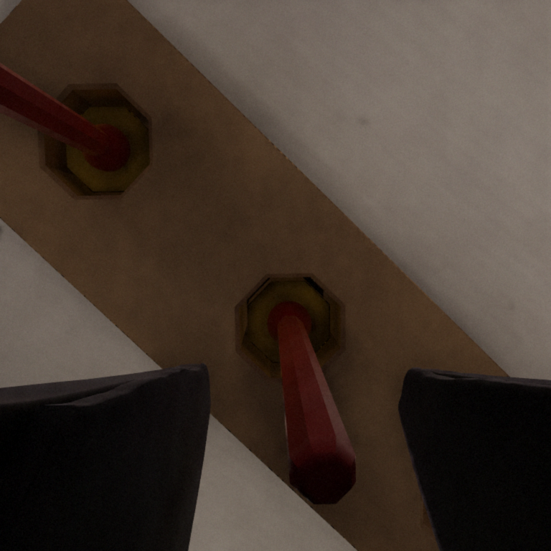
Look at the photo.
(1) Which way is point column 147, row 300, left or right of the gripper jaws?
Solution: Left, judging by the image.
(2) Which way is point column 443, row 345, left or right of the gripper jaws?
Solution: Right, judging by the image.
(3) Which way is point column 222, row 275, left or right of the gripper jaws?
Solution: Left, judging by the image.
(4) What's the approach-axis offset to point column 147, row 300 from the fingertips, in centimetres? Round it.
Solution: About 3 centimetres along the axis.
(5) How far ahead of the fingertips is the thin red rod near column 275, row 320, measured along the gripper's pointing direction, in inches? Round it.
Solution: Close to 1 inch.
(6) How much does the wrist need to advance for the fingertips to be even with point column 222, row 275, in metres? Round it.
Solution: Point column 222, row 275 is 0.03 metres ahead.
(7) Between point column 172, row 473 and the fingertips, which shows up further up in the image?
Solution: In the image, the fingertips appear further up.
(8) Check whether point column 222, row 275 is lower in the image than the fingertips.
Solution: No.
